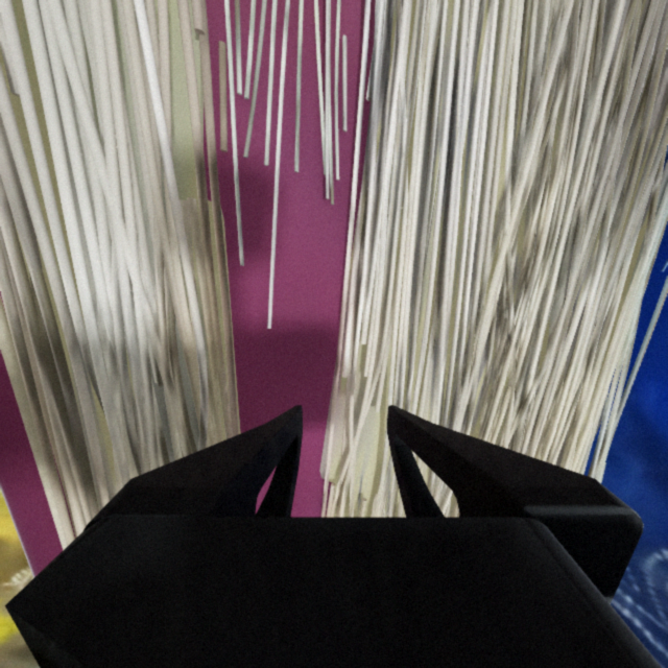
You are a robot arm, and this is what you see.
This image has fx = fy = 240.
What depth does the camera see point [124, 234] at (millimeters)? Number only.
95
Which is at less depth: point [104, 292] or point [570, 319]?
point [104, 292]
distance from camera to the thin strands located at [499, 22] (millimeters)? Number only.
115
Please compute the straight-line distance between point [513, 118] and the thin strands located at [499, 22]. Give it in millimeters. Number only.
45
